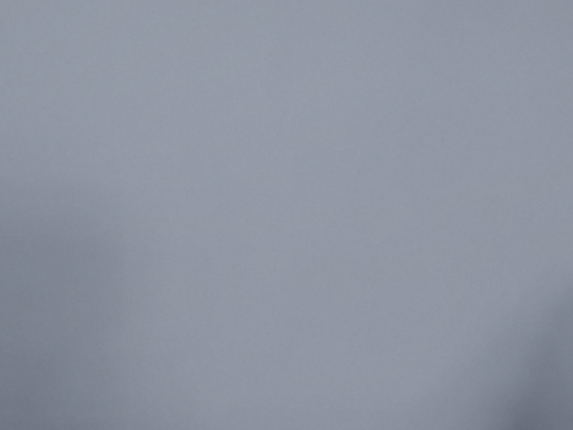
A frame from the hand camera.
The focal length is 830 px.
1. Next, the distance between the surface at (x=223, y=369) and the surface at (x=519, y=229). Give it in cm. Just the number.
4.2
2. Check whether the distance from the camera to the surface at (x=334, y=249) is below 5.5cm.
No
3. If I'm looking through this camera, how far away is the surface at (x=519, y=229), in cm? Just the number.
10.7
